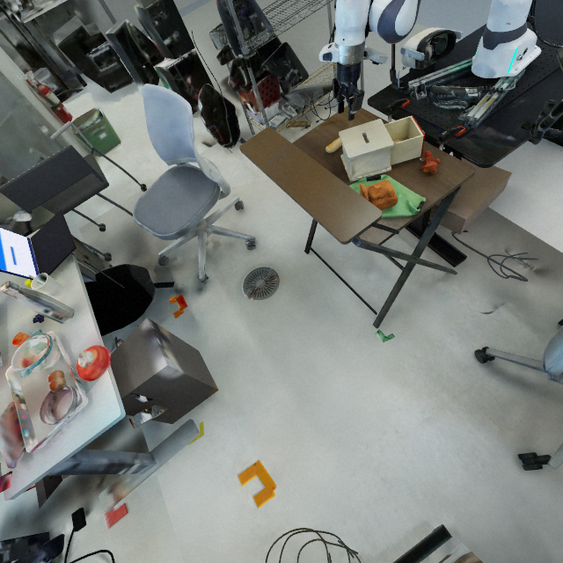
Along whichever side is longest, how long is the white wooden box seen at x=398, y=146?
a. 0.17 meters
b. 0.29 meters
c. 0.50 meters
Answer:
b. 0.29 meters
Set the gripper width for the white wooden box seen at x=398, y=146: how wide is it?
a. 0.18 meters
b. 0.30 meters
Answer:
a. 0.18 meters
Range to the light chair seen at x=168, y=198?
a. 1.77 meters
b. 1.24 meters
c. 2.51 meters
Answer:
a. 1.77 meters
